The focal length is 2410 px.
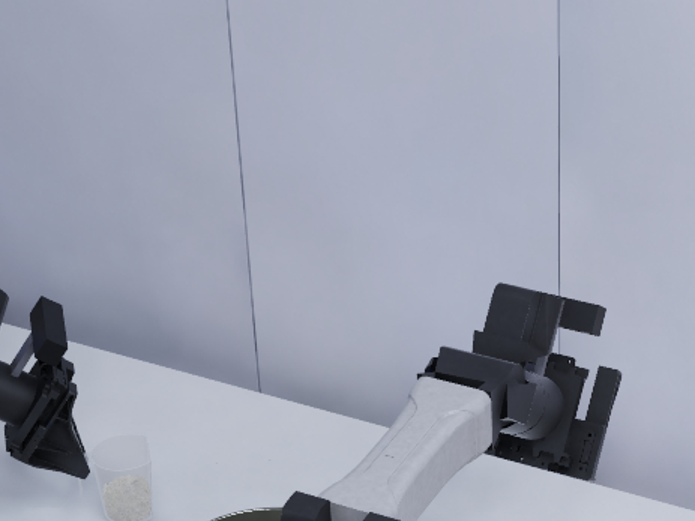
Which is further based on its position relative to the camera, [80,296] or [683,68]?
[80,296]

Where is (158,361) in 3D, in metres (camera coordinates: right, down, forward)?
(-0.231, 0.123, 2.941)

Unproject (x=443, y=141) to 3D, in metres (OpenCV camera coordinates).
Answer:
(0.101, -0.125, 2.547)

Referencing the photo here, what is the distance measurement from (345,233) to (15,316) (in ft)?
1.834

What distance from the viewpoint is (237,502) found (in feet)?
8.532

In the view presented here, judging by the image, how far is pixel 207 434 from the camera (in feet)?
8.897

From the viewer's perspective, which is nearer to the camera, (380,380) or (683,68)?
(683,68)

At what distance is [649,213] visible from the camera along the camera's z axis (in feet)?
8.051

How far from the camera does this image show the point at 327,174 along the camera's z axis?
2653 millimetres

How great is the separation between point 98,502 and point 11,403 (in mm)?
196

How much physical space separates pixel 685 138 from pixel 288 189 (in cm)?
50.3

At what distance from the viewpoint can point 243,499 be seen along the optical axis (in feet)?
8.546

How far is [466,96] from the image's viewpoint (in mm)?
2504

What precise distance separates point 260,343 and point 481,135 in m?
0.457

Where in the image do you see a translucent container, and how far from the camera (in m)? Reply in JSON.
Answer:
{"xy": [125, 505], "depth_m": 2.555}

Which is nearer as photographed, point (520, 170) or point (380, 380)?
point (520, 170)

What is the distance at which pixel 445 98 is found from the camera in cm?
251.9

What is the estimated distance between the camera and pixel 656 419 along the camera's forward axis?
2.577 m
